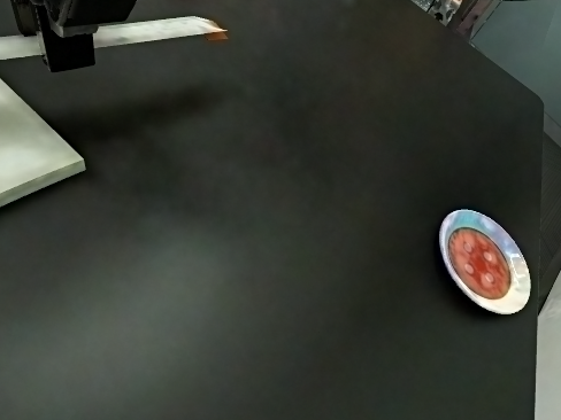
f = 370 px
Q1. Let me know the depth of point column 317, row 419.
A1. Approximately 183 mm.

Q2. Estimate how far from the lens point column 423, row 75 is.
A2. Approximately 405 mm.

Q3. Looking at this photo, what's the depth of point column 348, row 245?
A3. Approximately 246 mm.

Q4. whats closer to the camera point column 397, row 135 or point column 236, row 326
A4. Point column 236, row 326.

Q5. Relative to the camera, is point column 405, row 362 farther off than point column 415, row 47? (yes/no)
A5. No.

